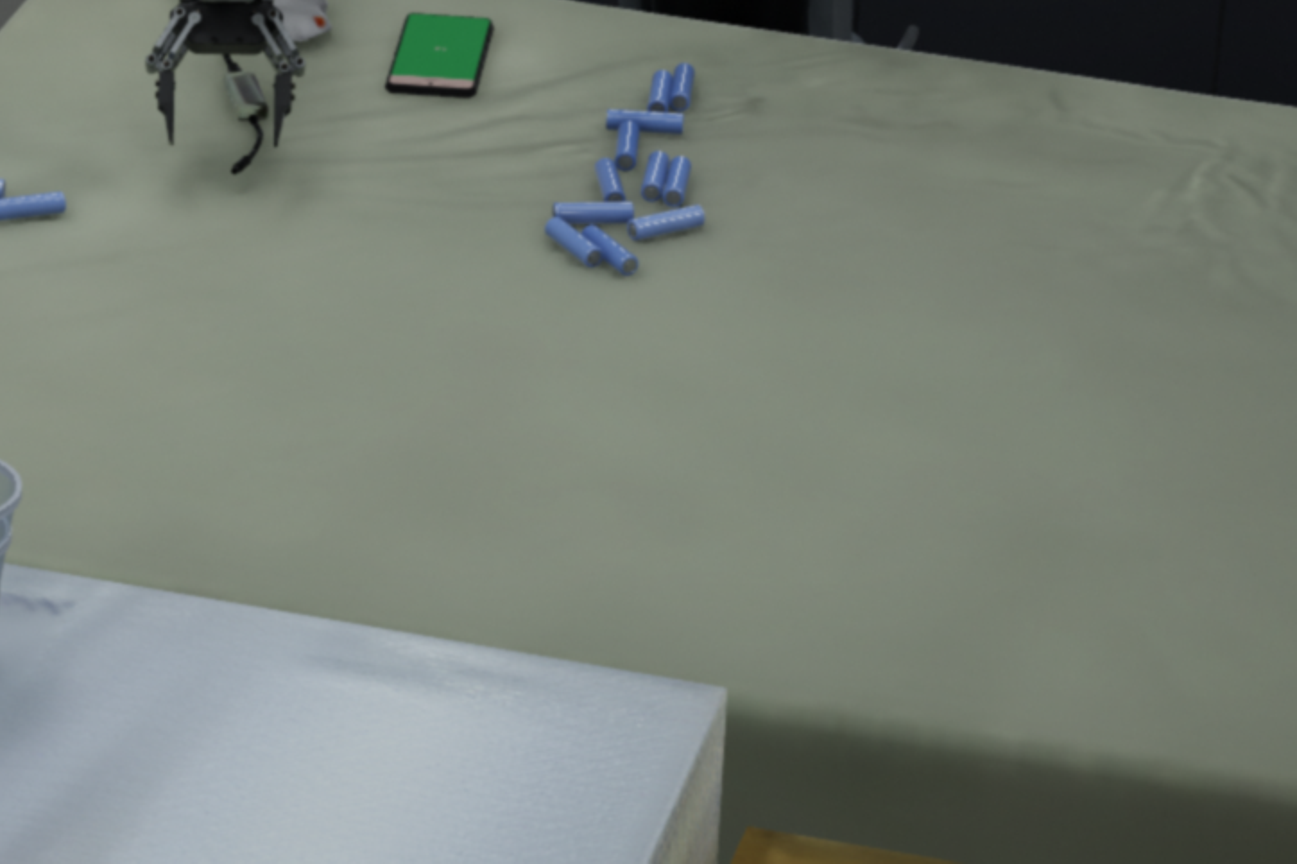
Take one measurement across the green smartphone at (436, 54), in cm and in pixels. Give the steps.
Real span ≈ 8.0 cm
Opposite edges: (394, 51), (485, 59)
Span in pixels = √((485 - 394)² + (59 - 51)²) = 91 px
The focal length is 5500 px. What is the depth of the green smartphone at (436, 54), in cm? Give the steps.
Distance from the camera = focal length × real span / span in pixels = 5500 × 8.0 / 91 = 483.5 cm
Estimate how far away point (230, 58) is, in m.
4.785
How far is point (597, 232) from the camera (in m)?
4.462
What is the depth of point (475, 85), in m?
4.741
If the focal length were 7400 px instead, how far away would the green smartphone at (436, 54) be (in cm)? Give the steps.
Distance from the camera = focal length × real span / span in pixels = 7400 × 8.0 / 91 = 650.5 cm
